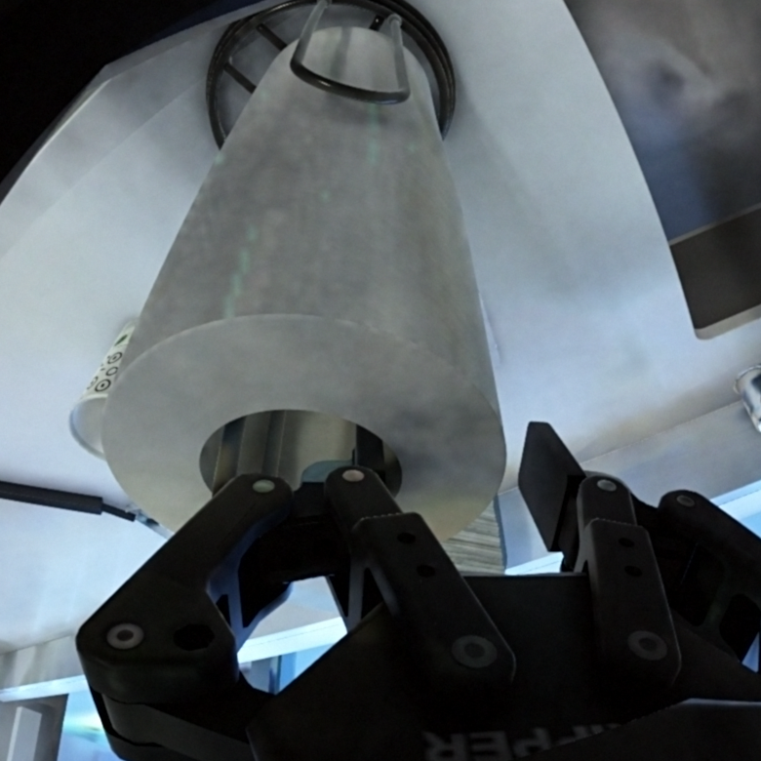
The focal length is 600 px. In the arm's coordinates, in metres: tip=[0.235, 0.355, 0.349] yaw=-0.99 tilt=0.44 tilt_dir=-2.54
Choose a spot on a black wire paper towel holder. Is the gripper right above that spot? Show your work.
Black wire paper towel holder: at (404, 20)
Spot straight below the gripper: (405, 124)
Offset right in the picture ≈ -0.007 m
Offset up in the picture ≈ 0.067 m
Picture right, in the arm's axes = (cos(yaw), sin(yaw)) = (cos(-0.99), sin(-0.99)) = (0.549, -0.836)
Picture up, in the arm's axes = (-sin(yaw), cos(yaw)) = (0.836, 0.549)
Move = offset right * picture right + offset up * picture up = -0.007 * (0.549, -0.836) + 0.067 * (0.836, 0.549) = (0.052, 0.043) m
Target = tip + move = (0.235, 0.355) + (0.052, 0.043) = (0.287, 0.398) m
Distance to move = sqrt(0.052^2 + 0.043^2) = 0.067 m
Lined up (within 0.02 m)? 0.067 >= 0.02, so no
